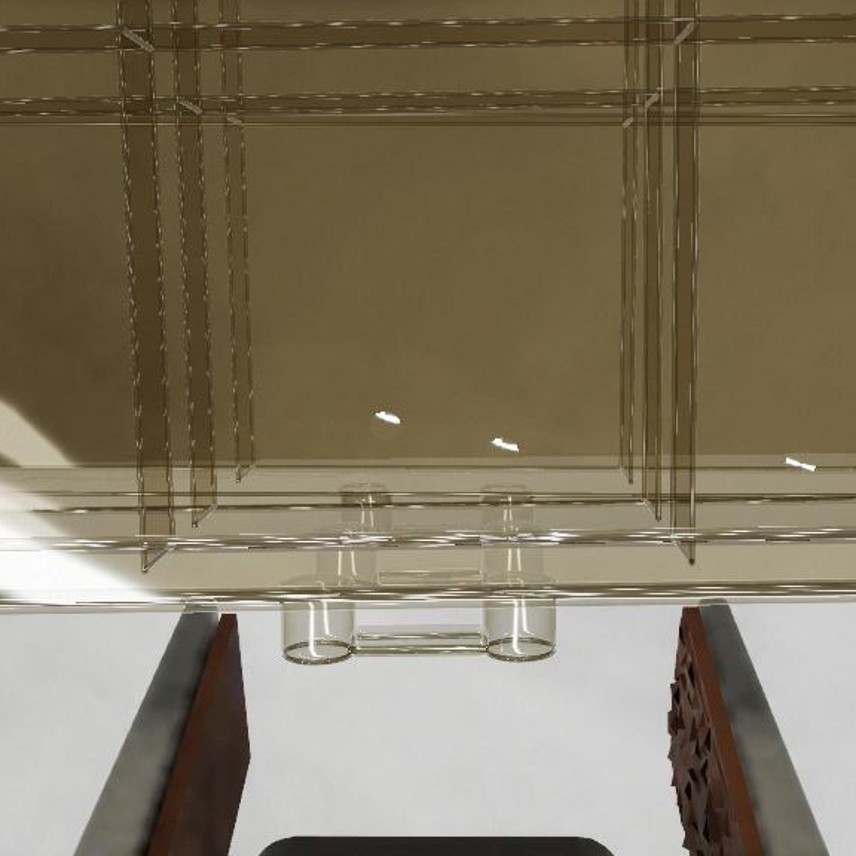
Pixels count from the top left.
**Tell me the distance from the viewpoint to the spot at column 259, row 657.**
25.7 cm

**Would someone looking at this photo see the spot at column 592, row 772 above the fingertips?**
no

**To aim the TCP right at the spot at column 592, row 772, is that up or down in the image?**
down

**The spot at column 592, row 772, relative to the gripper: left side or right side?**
right

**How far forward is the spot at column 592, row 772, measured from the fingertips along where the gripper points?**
5.9 cm

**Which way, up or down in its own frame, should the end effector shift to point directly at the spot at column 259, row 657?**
down

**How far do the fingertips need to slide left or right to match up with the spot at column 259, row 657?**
left: 4.0 cm

